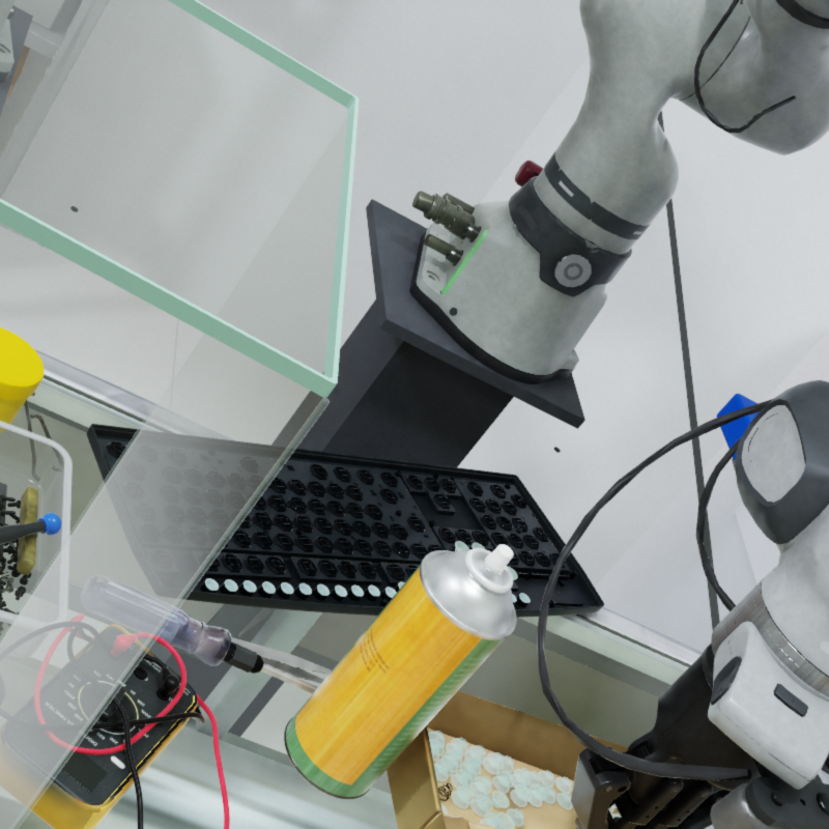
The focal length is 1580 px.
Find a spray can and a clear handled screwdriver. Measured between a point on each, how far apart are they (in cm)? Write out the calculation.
Spray can: at (340, 745), depth ≈ 92.0 cm
Clear handled screwdriver: at (202, 642), depth ≈ 95.3 cm
Difference in the image plane ≈ 10.0 cm
Depth difference = 95.3 - 92.0 = 3.3 cm
Distance = sqrt(difference in the image plane^2 + depth difference^2) = sqrt(10.0^2 + 3.3^2) = 10.5 cm
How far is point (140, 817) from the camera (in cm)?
81.1
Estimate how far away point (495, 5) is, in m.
2.726
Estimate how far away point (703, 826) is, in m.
0.999
